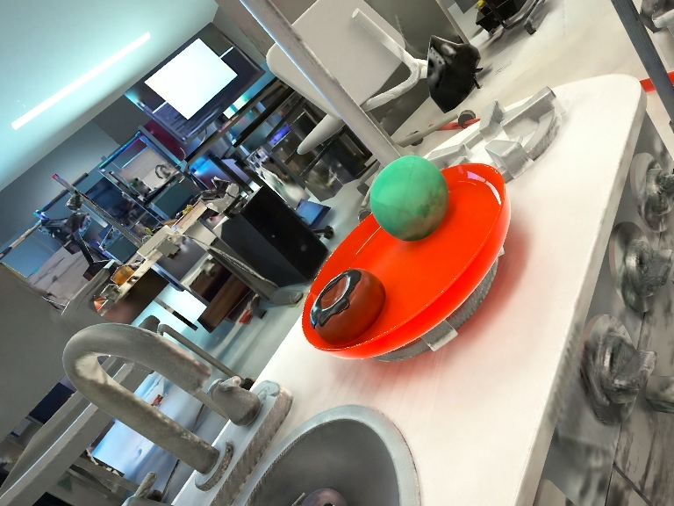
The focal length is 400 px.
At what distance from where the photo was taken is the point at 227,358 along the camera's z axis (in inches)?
74.88

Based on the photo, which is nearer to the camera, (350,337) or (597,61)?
(350,337)

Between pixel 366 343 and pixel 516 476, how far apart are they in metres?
0.095

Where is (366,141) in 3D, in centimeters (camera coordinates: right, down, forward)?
(3.7, -13.8, 49.2)

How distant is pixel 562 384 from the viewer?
0.189 m

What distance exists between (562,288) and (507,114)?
25.8cm

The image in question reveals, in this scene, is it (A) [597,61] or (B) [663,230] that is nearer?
(B) [663,230]

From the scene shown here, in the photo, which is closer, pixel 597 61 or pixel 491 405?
pixel 491 405

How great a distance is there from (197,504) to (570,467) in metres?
0.256

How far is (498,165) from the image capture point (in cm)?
36.1

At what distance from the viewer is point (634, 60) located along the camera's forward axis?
1.203 m

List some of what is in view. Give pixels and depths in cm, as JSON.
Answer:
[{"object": "tap handle", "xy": [242, 401], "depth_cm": 32.3}, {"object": "green rounded toy", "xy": [399, 203], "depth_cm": 28.3}, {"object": "grey knob", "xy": [663, 184], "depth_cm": 27.9}, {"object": "brown toy doughnut", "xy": [354, 306], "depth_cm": 26.2}]

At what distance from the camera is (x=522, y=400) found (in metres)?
0.188

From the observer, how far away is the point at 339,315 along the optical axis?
0.865ft

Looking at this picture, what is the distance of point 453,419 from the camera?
0.683 feet

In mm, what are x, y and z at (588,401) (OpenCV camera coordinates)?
(135, 80, 212)

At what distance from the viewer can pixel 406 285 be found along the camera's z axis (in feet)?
0.911

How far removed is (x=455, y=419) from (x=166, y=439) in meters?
0.213
